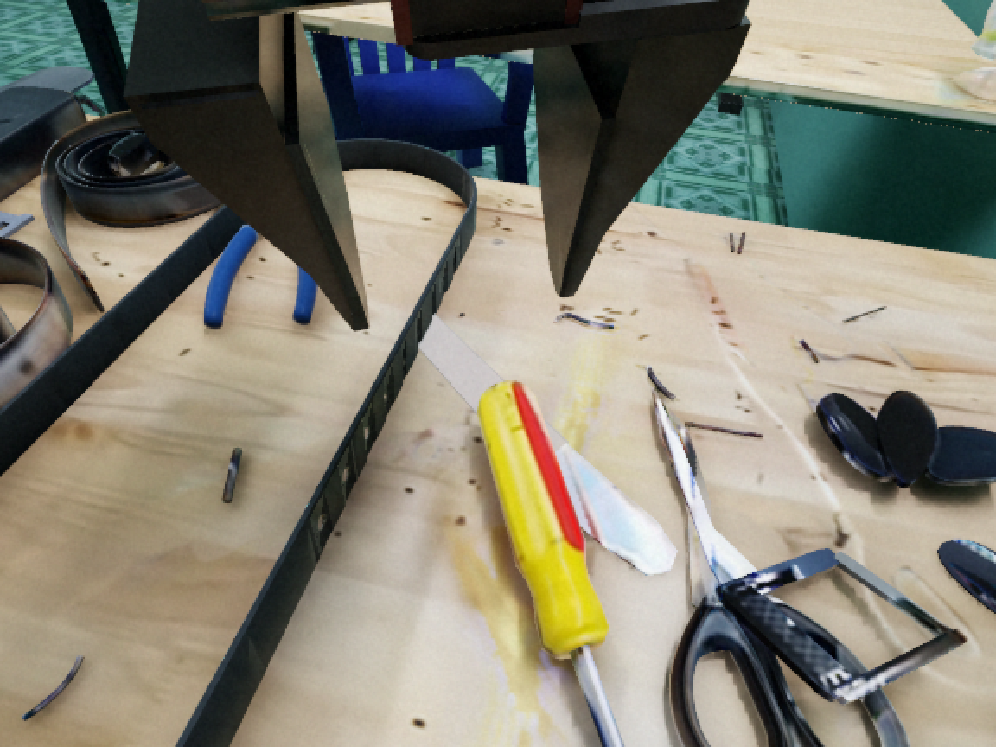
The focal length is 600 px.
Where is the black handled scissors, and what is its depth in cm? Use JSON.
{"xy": [770, 695], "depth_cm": 19.5}
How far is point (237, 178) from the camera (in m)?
0.116
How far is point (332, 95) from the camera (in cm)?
107.0
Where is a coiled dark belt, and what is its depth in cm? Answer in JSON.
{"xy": [111, 146], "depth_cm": 40.0}
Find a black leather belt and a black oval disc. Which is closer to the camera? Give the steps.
Black leather belt: at (170, 279), depth ≈ 32.4 cm
Black oval disc: at (915, 424), depth ≈ 27.0 cm
Compare the depths: 27.0 < 32.4
Answer: black oval disc
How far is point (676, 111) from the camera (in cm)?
12.1
